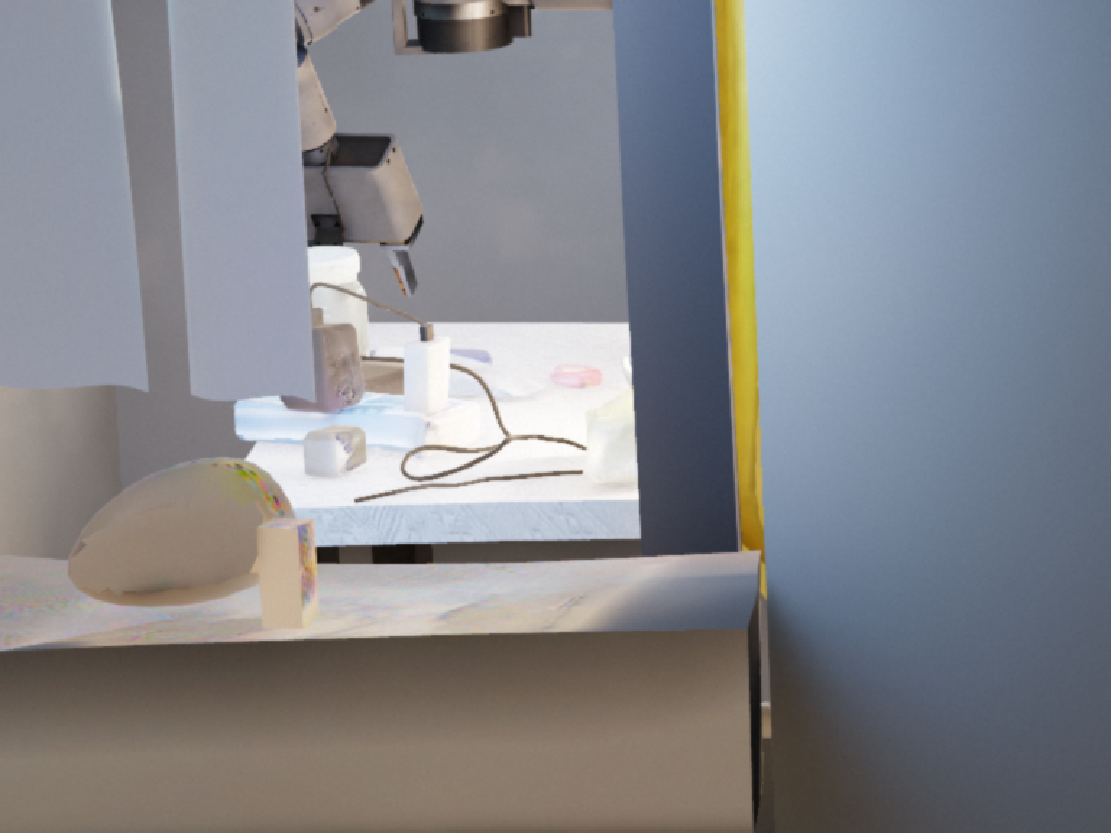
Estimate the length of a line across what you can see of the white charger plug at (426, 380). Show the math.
Physical size ≈ 7.0 cm
Edges: (426, 323), (426, 413)
Size in the image = 413 - 323 = 90 px
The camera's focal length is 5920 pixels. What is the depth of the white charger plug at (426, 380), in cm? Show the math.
Depth = focal length * physical size / size in the image = 5920 * 7.0 / 90 = 460.4 cm
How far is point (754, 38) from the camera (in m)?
4.125
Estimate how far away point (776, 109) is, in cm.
413.3
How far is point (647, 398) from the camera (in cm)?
426.4
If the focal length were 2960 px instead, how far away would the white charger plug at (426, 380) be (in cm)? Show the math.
Depth = focal length * physical size / size in the image = 2960 * 7.0 / 90 = 230.2 cm
